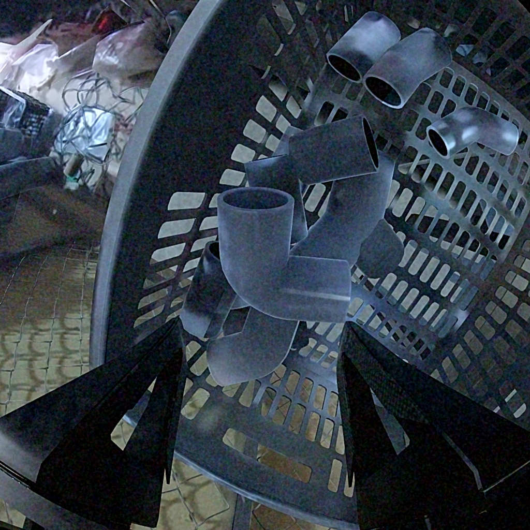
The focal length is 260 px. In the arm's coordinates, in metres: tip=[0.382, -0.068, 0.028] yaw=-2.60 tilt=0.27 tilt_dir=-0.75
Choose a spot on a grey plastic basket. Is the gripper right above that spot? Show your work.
Grey plastic basket: at (190, 76)
Where the gripper would land: (269, 280)
Error right in the image ≈ -0.036 m
Error up in the image ≈ 0.107 m
Image right, in the arm's axes = (cos(yaw), sin(yaw)) = (cos(-2.60), sin(-2.60)) = (-0.857, -0.516)
Image up, in the arm's axes = (-sin(yaw), cos(yaw)) = (0.516, -0.857)
Move = error right * image right + error up * image up = -0.036 * (-0.857, -0.516) + 0.107 * (0.516, -0.857) = (0.086, -0.073) m
Goal = tip + move = (0.382, -0.068) + (0.086, -0.073) = (0.468, -0.141) m
Distance to move = sqrt(0.086^2 + (-0.073)^2) = 0.113 m
Lined up (within 0.02 m)? 0.113 >= 0.02, so no
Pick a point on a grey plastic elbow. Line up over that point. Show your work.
Grey plastic elbow: at (249, 266)
Where the gripper would land: (269, 280)
Error right in the image ≈ -0.012 m
Error up in the image ≈ 0.009 m
Image right, in the arm's axes = (cos(yaw), sin(yaw)) = (cos(-2.60), sin(-2.60)) = (-0.857, -0.516)
Image up, in the arm's axes = (-sin(yaw), cos(yaw)) = (0.516, -0.857)
Move = error right * image right + error up * image up = -0.012 * (-0.857, -0.516) + 0.009 * (0.516, -0.857) = (0.015, -0.002) m
Goal = tip + move = (0.382, -0.068) + (0.015, -0.002) = (0.397, -0.070) m
Distance to move = sqrt(0.015^2 + (-0.002)^2) = 0.015 m
Lined up before the move (within 0.02 m)? 0.015 < 0.02, so yes
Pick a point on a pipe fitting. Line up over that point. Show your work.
Pipe fitting: at (253, 347)
Where the gripper would land: (269, 280)
Error right in the image ≈ -0.012 m
Error up in the image ≈ -0.067 m
Image right, in the arm's axes = (cos(yaw), sin(yaw)) = (cos(-2.60), sin(-2.60)) = (-0.857, -0.516)
Image up, in the arm's axes = (-sin(yaw), cos(yaw)) = (0.516, -0.857)
Move = error right * image right + error up * image up = -0.012 * (-0.857, -0.516) + (-0.067) * (0.516, -0.857) = (-0.024, 0.064) m
Goal = tip + move = (0.382, -0.068) + (-0.024, 0.064) = (0.358, -0.004) m
Distance to move = sqrt((-0.024)^2 + 0.064^2) = 0.068 m
Lined up before the move (within 0.02 m)? 0.068 >= 0.02, so no
